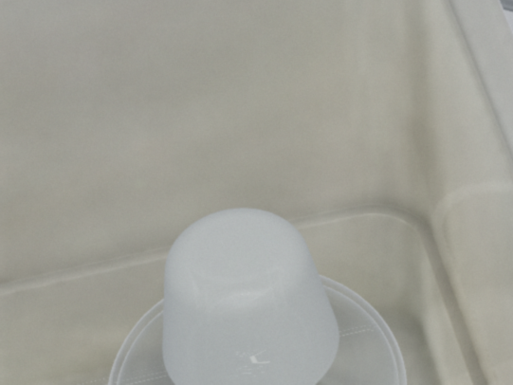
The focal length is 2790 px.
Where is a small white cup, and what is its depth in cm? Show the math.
Position in the image: (218, 299)
Opposite edges: (164, 296), (327, 296)
Size in pixels = 327 − 164 = 163 px
Physical size ≈ 4.1 cm
Depth = focal length × physical size ÷ size in pixels = 2790 × 4.1 ÷ 163 = 70.2 cm
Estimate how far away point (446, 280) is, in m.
0.749
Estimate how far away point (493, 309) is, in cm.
69.4
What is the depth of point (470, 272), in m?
0.716
